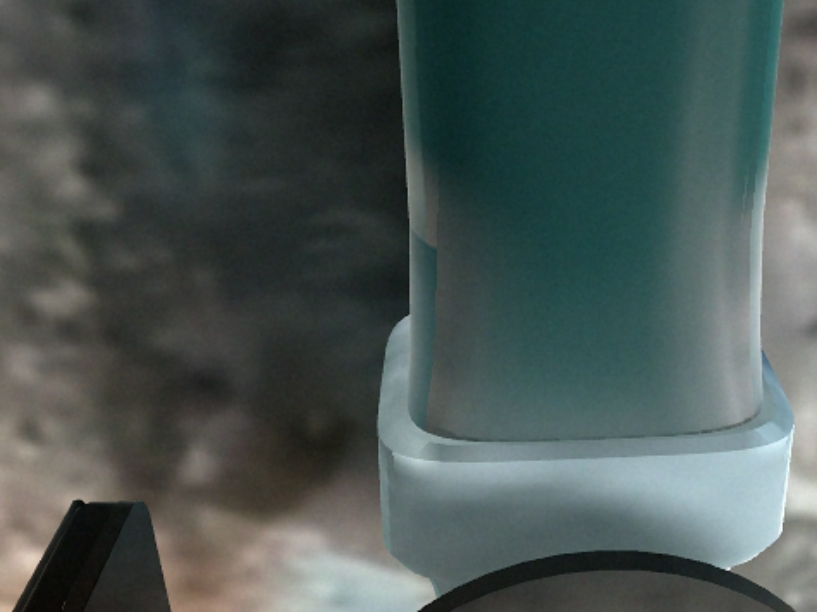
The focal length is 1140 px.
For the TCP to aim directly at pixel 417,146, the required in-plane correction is 0.020 m to the left and 0.027 m up.
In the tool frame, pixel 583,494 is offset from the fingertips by 0.003 m to the right, 0.024 m down and 0.029 m forward.
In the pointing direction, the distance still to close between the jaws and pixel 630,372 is 0.030 m.
